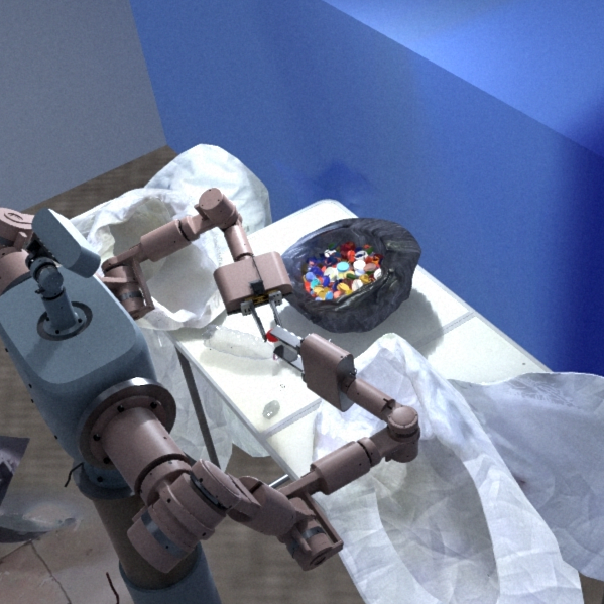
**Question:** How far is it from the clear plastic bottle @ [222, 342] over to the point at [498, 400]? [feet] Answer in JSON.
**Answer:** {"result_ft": 2.2}

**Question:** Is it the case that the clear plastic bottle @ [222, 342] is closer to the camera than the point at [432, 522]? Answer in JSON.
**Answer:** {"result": false}

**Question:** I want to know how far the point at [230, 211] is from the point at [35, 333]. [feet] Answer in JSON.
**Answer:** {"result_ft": 2.2}

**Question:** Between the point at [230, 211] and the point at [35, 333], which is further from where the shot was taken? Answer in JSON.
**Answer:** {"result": "point at [230, 211]"}

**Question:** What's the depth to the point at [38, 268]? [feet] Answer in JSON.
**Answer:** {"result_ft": 4.9}

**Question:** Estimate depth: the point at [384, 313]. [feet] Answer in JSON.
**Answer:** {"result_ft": 7.4}

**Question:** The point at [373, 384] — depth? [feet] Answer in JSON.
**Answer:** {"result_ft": 6.9}

